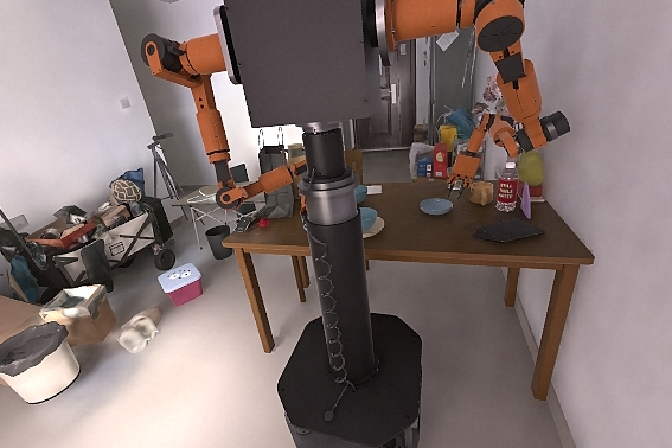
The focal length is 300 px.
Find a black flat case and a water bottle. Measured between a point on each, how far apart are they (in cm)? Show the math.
Black flat case: at (491, 231), depth ≈ 109.1 cm
Water bottle: at (509, 202), depth ≈ 122.6 cm
Gap in the image plane ≈ 18.4 cm
Depth gap = 122.6 - 109.1 = 13.5 cm
Total distance = √(gap in the image plane² + depth gap²) = √(18.4² + 13.5²) = 22.8 cm
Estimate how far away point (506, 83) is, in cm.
61.6
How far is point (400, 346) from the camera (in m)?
1.114
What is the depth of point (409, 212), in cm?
135.9
